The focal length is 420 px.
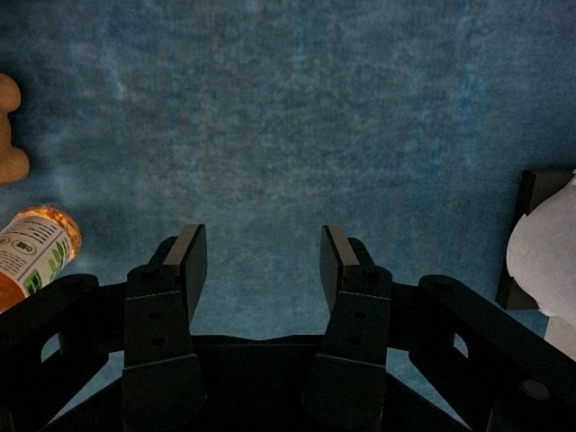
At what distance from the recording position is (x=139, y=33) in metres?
0.383

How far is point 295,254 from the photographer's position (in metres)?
0.479

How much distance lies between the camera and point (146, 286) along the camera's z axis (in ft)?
0.355

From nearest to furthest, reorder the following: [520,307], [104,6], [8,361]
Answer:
1. [8,361]
2. [104,6]
3. [520,307]

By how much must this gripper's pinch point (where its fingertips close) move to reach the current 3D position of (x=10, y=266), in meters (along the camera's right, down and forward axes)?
(-0.194, 0.023, 0.151)

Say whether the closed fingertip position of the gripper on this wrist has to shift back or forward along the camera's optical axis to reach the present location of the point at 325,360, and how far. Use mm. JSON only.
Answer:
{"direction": "back", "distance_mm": 86}

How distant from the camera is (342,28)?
0.401 metres

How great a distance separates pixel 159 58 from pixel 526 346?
389 mm

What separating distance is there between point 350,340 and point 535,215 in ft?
1.510

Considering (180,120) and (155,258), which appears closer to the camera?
(155,258)

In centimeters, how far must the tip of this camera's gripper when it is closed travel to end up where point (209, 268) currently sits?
32.8

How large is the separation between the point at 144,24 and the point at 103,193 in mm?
168

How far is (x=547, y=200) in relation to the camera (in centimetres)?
46.1

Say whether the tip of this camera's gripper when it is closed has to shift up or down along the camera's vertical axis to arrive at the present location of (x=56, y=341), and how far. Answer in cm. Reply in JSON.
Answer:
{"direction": "down", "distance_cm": 13.1}

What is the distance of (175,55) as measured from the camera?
0.393 meters

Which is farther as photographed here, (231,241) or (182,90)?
(231,241)

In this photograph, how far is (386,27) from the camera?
40.5 cm

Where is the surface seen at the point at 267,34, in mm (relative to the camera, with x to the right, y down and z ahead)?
(-19, -170, 395)

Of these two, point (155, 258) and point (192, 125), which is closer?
point (155, 258)

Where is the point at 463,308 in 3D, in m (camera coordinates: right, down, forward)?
(0.042, 0.022, 0.102)

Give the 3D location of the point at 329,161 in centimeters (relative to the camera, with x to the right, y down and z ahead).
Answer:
(4.4, -5.8, 44.5)

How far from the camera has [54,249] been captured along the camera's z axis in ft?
1.221

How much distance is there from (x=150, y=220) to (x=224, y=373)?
0.390m

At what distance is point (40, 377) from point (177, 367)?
0.148ft

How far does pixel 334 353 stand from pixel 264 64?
370 millimetres

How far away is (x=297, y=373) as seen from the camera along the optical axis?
3.15 inches

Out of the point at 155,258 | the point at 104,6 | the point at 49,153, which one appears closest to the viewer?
the point at 155,258
